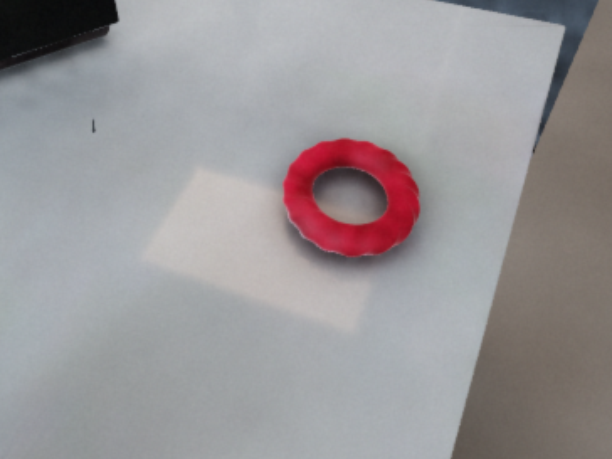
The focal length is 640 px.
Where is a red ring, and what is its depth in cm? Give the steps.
Location: (350, 234)
Edges: (282, 197), (420, 197)
Apparent span = 420 - 282 = 138 px
Real span ≈ 7.3 cm
Depth = focal length * real span / apparent span = 640 * 7.3 / 138 = 33.9 cm
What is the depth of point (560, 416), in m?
1.015
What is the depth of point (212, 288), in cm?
32.8
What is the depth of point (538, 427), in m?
1.005
